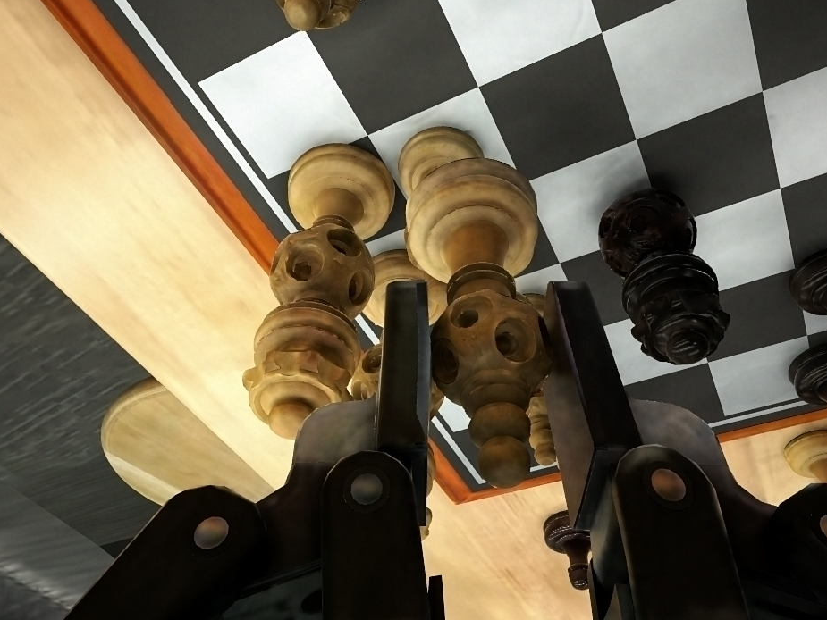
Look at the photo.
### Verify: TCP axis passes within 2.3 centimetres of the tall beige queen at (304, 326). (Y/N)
N.

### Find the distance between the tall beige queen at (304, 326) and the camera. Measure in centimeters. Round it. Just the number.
17

